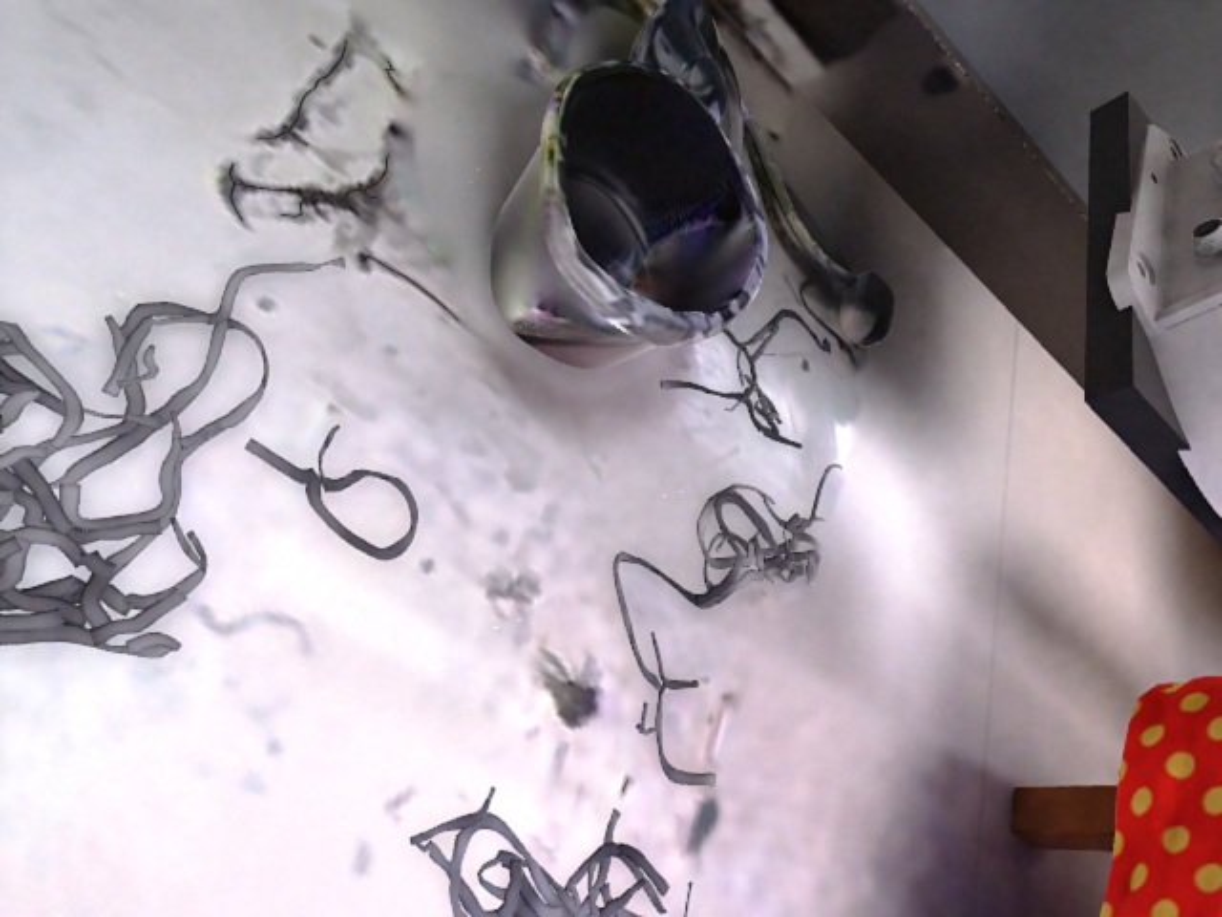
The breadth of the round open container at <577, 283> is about 12.8 cm.
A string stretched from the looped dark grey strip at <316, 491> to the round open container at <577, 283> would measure 13.9 cm.
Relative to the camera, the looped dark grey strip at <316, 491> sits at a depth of 36.6 cm.
